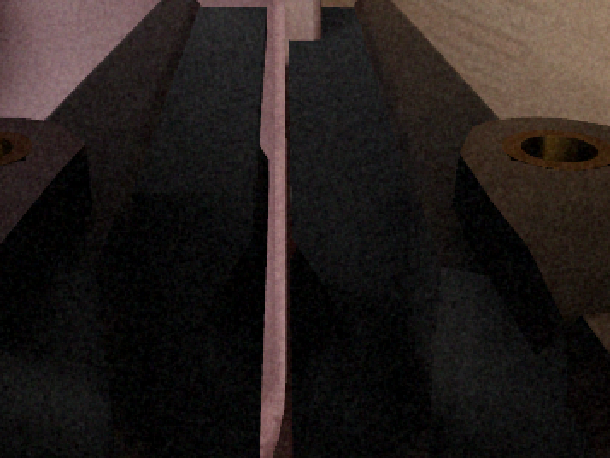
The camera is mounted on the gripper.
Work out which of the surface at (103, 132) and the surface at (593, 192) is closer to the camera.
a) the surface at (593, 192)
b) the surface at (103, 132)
a
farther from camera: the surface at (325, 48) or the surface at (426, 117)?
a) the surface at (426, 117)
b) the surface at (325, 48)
b
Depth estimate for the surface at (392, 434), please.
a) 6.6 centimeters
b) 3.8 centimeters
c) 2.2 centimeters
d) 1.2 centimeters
a
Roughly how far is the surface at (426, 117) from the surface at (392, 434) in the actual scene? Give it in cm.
2.3 centimeters
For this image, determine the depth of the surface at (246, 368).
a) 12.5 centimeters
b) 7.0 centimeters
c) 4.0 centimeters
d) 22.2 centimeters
b
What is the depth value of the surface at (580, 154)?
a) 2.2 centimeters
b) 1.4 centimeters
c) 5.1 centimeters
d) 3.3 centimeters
c
